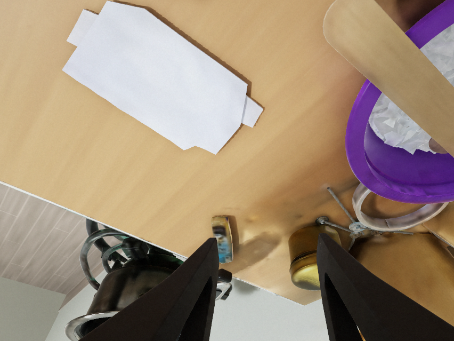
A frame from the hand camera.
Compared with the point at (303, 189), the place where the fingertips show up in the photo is lower.
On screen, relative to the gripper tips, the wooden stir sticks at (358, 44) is higher.
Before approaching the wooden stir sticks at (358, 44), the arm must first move 4.4 cm to the right and 7.4 cm up.
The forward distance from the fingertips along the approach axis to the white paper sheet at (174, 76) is 12.0 cm.
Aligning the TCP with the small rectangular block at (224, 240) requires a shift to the left.
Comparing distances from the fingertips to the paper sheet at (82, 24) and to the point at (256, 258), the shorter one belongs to the paper sheet at (82, 24).
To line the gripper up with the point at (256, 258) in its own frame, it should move 1.0 cm to the left and 20.2 cm down.
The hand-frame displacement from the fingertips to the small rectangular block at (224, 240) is 4.8 cm to the left, 14.6 cm down and 16.5 cm forward.
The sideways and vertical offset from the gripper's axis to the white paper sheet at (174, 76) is 6.8 cm to the left and 5.0 cm up.
